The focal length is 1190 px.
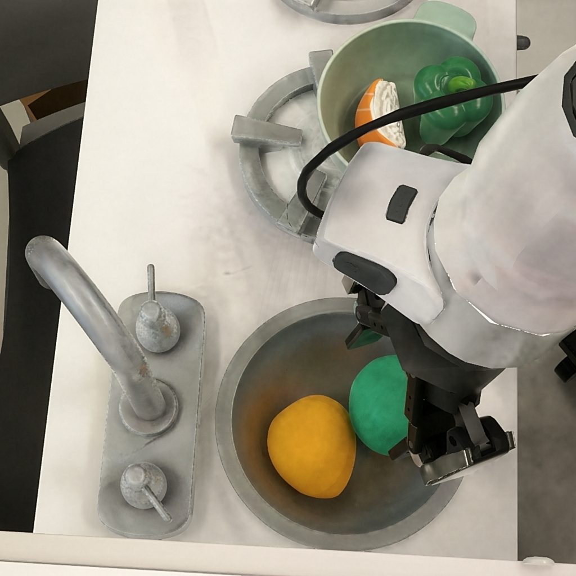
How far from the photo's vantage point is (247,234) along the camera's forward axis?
80.2 centimetres

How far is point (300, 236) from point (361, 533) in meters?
0.196

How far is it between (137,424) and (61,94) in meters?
0.850

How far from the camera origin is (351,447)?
2.506 ft

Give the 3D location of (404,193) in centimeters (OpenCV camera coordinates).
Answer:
(5.5, -4.4, 55.6)

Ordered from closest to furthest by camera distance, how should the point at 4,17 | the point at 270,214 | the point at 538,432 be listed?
the point at 270,214 < the point at 4,17 < the point at 538,432

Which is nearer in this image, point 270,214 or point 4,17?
point 270,214

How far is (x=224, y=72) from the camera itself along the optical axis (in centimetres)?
84.1

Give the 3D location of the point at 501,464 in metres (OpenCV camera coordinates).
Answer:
(0.135, 0.111, 0.752)

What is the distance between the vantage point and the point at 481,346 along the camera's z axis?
0.546 metres

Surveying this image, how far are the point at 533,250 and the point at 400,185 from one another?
106 mm

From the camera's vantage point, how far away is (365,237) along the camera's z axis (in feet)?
1.796

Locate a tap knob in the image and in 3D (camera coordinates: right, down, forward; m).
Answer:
(135, 486), at (-0.088, 0.114, 0.684)

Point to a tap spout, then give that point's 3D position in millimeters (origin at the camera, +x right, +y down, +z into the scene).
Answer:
(58, 273), at (-120, -7, 621)

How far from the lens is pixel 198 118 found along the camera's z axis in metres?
0.830

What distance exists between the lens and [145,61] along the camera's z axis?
844mm

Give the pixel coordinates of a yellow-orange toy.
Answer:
(329,439)

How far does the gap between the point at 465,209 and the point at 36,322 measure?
81.4 cm

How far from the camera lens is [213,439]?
757mm

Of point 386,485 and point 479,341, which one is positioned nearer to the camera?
point 479,341
